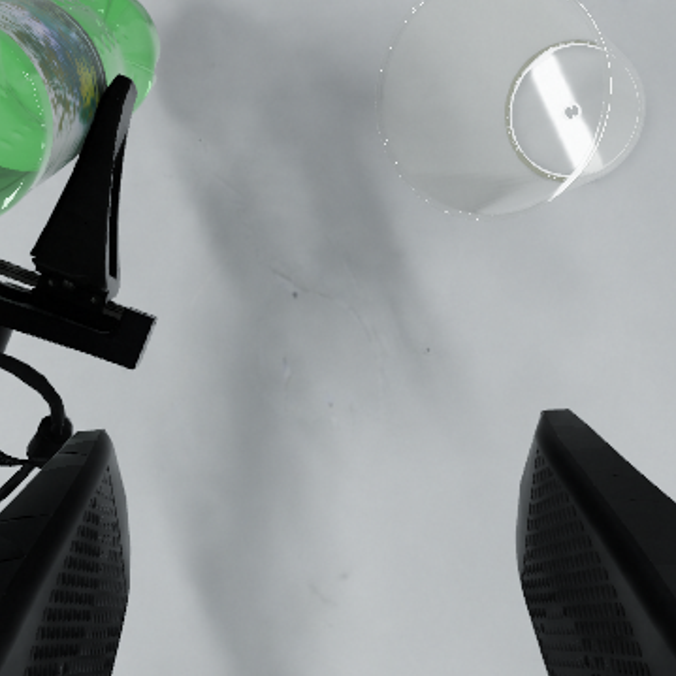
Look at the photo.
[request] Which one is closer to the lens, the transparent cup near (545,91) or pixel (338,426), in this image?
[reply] The transparent cup near (545,91).
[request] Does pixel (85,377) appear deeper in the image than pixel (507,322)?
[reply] Yes.
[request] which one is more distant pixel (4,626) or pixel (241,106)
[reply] Pixel (241,106).
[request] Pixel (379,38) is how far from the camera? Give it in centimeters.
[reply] ~39.9 centimetres.
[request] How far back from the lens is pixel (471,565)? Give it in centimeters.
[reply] ~41.7 centimetres.
